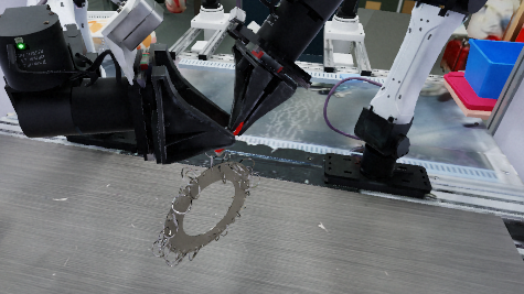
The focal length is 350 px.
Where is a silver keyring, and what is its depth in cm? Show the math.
Position in the image: (171, 241)
Endpoints: (169, 266), (229, 160)
Size in pixels = √((229 - 169)² + (266 - 160)²) = 122 px
True size ≈ 15.2 cm
Distance from the camera = focal length · true size / size in pixels = 350 · 15.2 / 122 = 43.6 cm
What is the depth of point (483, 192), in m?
0.690
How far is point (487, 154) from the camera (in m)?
0.782
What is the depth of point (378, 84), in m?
0.688
